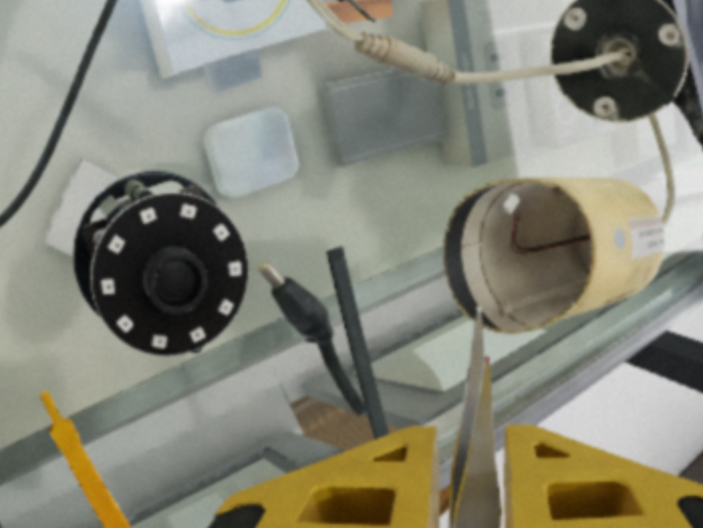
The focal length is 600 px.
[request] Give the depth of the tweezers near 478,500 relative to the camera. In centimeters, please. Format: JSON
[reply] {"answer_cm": 7.7}
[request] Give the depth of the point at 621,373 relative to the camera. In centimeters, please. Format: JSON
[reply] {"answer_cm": 172.8}
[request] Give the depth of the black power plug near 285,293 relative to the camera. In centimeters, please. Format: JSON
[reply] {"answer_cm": 22.6}
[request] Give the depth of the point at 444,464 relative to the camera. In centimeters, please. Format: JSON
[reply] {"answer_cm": 30.2}
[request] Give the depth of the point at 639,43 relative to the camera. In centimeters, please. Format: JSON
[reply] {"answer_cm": 25.4}
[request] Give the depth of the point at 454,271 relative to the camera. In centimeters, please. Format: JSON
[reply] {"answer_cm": 27.4}
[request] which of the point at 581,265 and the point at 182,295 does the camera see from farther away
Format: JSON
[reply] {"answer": "point at 581,265"}
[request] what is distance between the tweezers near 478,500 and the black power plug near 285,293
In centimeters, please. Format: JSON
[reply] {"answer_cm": 15.6}
